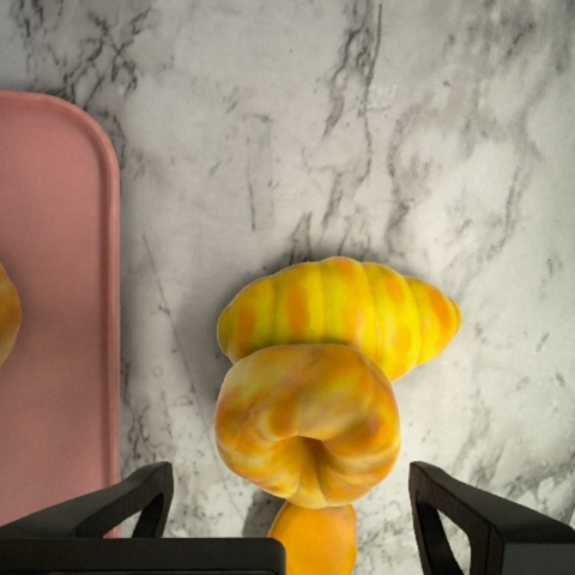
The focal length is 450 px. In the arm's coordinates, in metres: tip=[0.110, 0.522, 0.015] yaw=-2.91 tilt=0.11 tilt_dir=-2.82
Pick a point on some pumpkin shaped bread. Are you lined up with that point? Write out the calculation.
Pumpkin shaped bread: at (338, 430)
Going straight down, the gripper lands at: (283, 438)
Offset right in the picture: about 0.023 m
Offset up in the picture: about 0.008 m
Picture right, in the arm's axes = (cos(yaw), sin(yaw)) = (cos(-2.91), sin(-2.91)) = (-0.973, -0.230)
Picture up, in the arm's axes = (-sin(yaw), cos(yaw)) = (0.230, -0.973)
Move = offset right * picture right + offset up * picture up = 0.023 * (-0.973, -0.230) + 0.008 * (0.230, -0.973) = (-0.021, -0.013) m
Target = tip + move = (0.110, 0.522) + (-0.021, -0.013) = (0.089, 0.509) m
Distance to move = sqrt((-0.021)^2 + (-0.013)^2) = 0.025 m
Lined up (within 0.02 m)? 0.025 >= 0.02, so no
